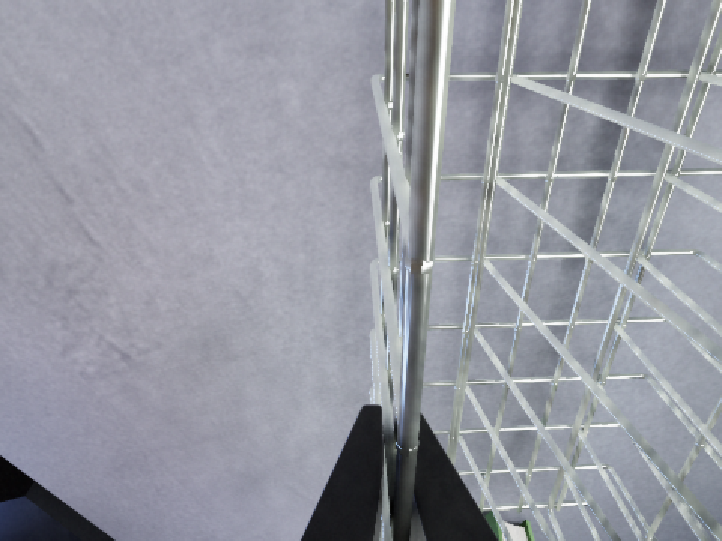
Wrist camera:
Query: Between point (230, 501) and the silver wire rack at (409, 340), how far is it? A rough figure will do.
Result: 28 centimetres.
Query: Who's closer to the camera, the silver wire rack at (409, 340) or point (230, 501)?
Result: The silver wire rack at (409, 340).
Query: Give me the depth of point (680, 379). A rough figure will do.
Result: 22 centimetres.
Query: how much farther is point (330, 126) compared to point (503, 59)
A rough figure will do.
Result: 4 centimetres.
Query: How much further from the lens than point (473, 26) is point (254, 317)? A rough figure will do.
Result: 7 centimetres.
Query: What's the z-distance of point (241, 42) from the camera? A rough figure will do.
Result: 15 centimetres.
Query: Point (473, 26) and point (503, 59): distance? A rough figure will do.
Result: 3 centimetres.
